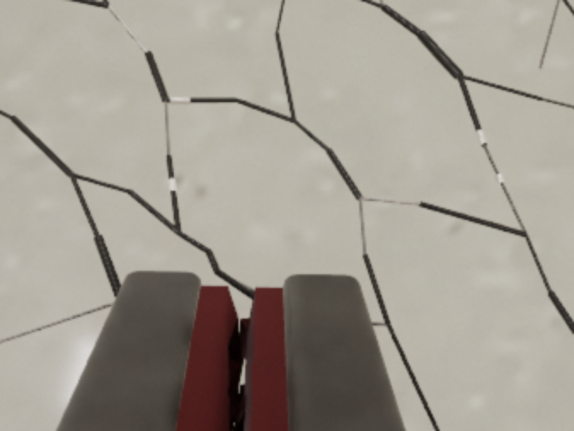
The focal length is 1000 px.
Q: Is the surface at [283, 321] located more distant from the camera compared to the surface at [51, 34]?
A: no
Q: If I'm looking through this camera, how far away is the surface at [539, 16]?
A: 20.3 cm
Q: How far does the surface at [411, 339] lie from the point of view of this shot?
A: 16.4 cm
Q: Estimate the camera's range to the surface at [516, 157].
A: 18.5 cm
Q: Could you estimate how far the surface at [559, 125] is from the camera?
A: 18.9 cm
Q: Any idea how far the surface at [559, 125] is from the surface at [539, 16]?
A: 2.7 cm
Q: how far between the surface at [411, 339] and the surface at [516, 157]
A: 4.3 cm
